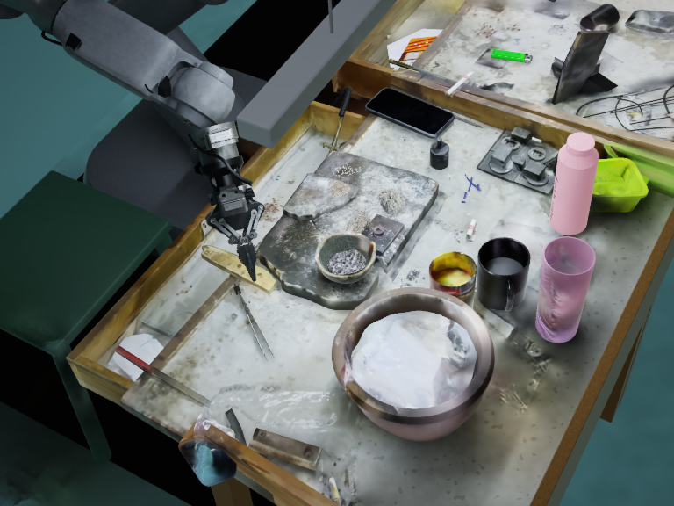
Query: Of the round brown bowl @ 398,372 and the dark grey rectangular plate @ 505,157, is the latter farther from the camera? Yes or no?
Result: yes
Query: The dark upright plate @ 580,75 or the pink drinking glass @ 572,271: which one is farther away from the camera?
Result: the dark upright plate
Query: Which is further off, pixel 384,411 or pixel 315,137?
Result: pixel 315,137
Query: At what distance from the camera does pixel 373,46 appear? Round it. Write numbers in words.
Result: two hundred twenty-three centimetres
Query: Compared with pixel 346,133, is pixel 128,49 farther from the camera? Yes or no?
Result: no
